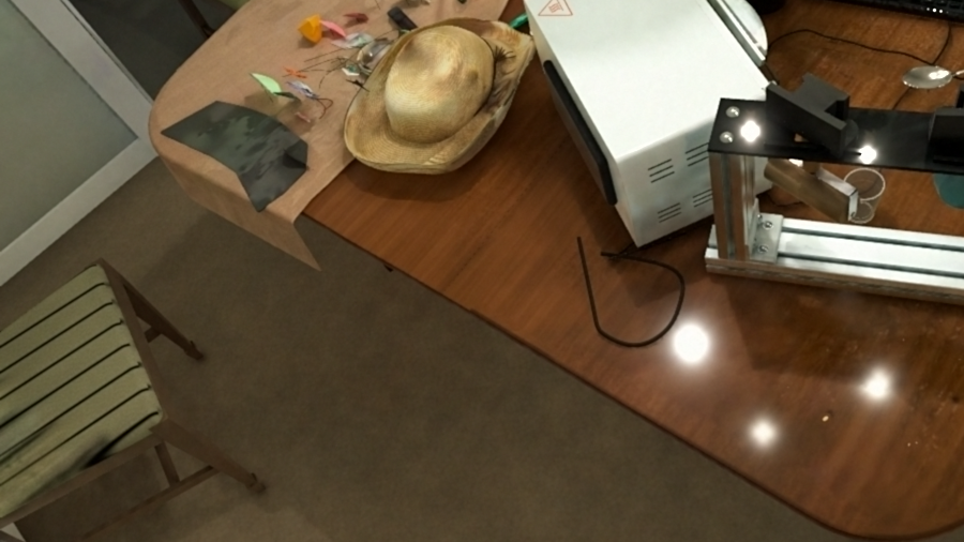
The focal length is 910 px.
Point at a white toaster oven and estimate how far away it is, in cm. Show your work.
Position in the image: (652, 29)
Edge pixels: (567, 128), (766, 40)
Apparent span = sqrt((766 - 567)^2 + (128 - 40)^2) = 218 px
Real span ≈ 28.4 cm
Distance = focal length * real span / apparent span = 910 * 28.4 / 218 = 118.6 cm
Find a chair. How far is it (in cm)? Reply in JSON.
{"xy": [90, 388], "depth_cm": 180.8}
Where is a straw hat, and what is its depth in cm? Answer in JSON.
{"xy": [435, 64], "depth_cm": 139.0}
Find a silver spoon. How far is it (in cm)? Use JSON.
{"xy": [935, 73], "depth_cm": 127.1}
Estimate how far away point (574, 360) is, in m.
1.229
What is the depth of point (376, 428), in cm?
213.2
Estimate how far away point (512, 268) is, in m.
1.327
